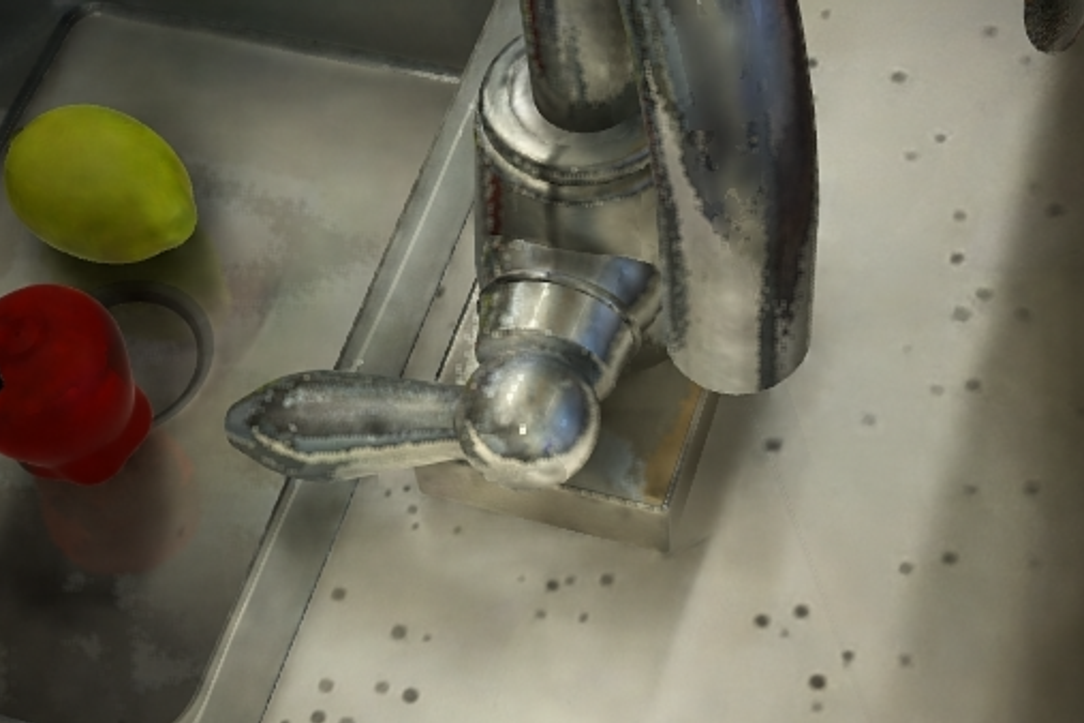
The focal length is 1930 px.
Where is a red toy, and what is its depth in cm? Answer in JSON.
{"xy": [69, 418], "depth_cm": 42.4}
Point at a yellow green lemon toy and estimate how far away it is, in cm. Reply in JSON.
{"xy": [71, 174], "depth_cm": 46.6}
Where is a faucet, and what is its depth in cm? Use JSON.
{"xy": [749, 255], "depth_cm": 21.5}
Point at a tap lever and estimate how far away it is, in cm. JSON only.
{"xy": [334, 426], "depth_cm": 34.1}
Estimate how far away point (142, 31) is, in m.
0.53
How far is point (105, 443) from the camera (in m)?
0.44
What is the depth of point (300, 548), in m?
0.37
